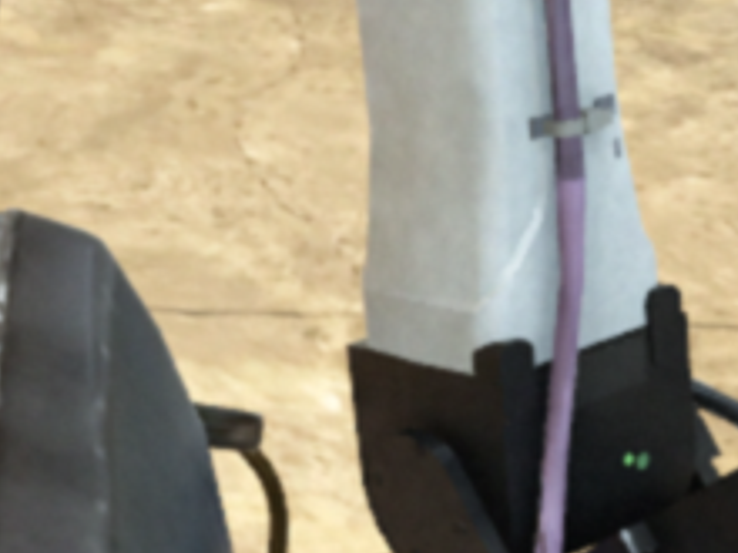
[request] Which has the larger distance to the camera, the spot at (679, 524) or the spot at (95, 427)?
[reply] spot at (679, 524)
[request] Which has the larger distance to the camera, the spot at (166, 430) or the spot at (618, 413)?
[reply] spot at (618, 413)
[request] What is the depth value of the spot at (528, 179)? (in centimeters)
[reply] 58.3
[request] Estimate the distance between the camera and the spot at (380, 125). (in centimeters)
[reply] 60.4
